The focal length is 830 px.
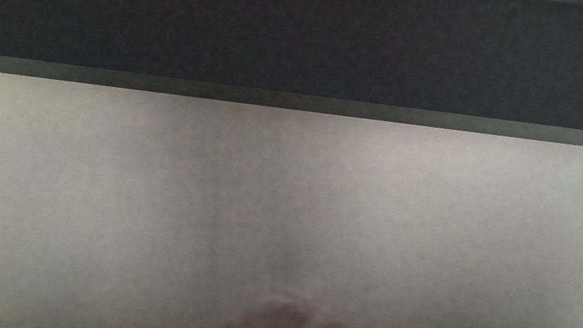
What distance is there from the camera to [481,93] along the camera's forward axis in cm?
8.2

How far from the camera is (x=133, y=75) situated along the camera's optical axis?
0.076 metres

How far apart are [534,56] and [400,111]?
0.073ft

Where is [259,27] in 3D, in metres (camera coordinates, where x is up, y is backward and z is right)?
(0.014, -0.087, -0.003)

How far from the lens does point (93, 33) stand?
81 millimetres

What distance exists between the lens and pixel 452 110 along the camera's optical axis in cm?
7.8

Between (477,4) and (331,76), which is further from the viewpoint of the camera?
(477,4)

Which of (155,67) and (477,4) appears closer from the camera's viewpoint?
(155,67)

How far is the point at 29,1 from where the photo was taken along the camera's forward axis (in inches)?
3.35

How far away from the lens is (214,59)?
0.262ft

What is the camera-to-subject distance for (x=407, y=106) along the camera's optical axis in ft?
0.254

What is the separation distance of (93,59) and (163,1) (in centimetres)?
1.5

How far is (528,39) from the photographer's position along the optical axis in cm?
9.4

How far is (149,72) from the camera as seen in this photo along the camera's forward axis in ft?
0.250

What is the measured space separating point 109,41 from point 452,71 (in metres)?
0.034

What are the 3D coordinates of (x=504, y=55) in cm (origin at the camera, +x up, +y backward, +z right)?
(1.2, -9.0, 2.3)

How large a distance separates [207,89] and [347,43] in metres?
0.018

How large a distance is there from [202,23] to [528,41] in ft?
0.121

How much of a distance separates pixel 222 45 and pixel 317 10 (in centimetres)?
1.5

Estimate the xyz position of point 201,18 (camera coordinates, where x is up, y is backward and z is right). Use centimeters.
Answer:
(1.5, -8.7, -0.9)
